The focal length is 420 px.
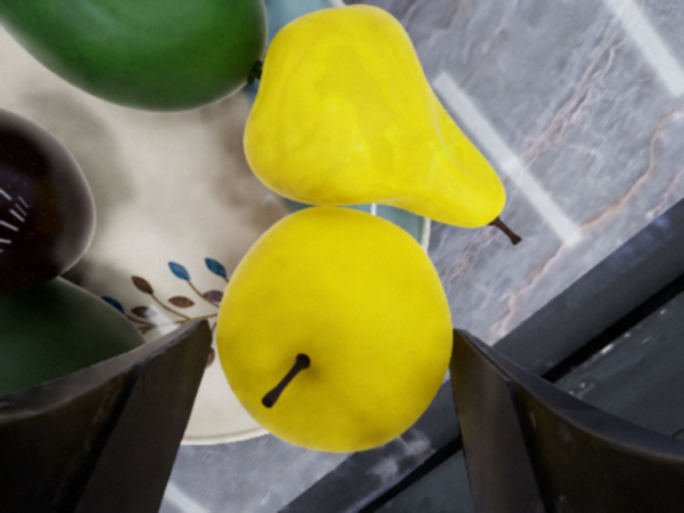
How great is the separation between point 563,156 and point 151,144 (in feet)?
0.555

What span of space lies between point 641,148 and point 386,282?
0.139m

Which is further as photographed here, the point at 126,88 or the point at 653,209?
the point at 653,209

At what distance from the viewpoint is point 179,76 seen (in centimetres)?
11.9

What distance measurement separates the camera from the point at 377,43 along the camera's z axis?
0.360ft

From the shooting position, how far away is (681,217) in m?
0.189

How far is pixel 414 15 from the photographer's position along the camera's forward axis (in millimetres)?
161

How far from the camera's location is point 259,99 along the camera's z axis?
0.396 ft

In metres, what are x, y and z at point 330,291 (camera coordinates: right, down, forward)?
(-0.003, 0.009, 0.110)

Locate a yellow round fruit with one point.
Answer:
(297, 333)

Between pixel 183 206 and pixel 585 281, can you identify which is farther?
pixel 585 281

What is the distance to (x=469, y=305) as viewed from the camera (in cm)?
19.3

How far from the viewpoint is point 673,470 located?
0.179 feet

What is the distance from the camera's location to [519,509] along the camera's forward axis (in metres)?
0.092

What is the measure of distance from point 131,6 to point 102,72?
0.021 metres

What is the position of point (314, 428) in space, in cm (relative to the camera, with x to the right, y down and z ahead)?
(-0.7, 4.7, 11.5)

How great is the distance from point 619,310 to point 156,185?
0.218 m

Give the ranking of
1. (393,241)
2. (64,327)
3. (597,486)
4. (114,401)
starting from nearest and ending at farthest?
1. (597,486)
2. (114,401)
3. (393,241)
4. (64,327)

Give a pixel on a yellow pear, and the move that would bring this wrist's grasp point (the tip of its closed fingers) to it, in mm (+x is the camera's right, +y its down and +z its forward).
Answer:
(338, 88), offset (4, -65, -36)
